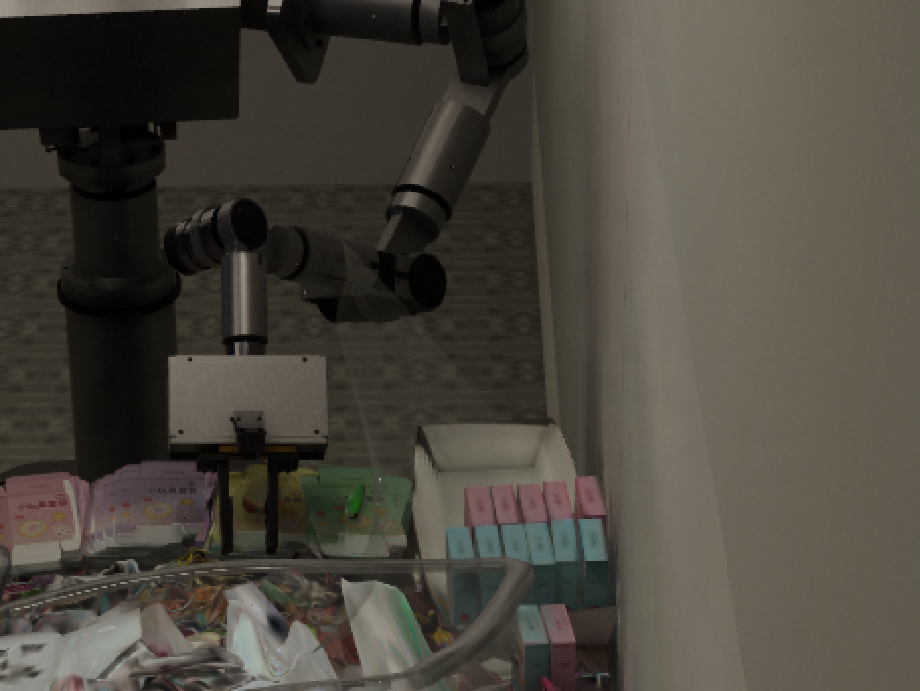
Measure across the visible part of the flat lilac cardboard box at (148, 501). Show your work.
Real span ≈ 8.3 cm
Endpoints: (116, 501), (204, 501)
Span in pixels = 204 - 116 = 88 px
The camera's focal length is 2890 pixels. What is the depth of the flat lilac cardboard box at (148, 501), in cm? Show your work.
Depth = focal length × real span / span in pixels = 2890 × 8.3 / 88 = 272.6 cm
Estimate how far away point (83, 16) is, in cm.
296.1
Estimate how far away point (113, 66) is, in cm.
306.0
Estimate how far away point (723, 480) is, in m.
1.53
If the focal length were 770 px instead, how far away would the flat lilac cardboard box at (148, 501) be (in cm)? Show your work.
Depth = focal length × real span / span in pixels = 770 × 8.3 / 88 = 72.6 cm
